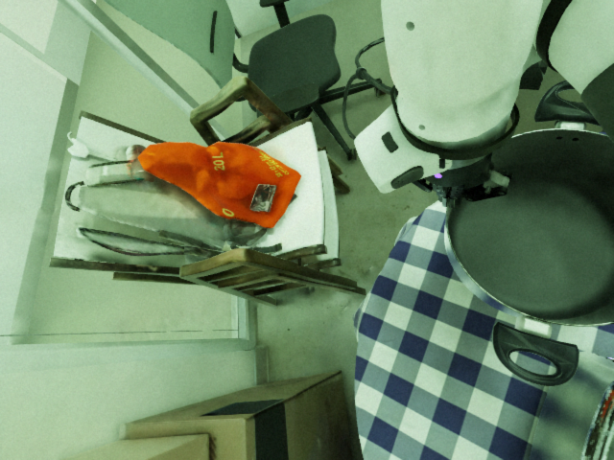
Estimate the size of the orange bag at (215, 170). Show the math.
Actual span ≈ 40.7 cm
Edges: (159, 142), (287, 206)
Span in pixels = √((287 - 159)² + (206 - 142)²) = 143 px
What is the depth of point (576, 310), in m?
0.420
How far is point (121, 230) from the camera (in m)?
0.903
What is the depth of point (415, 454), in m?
0.520
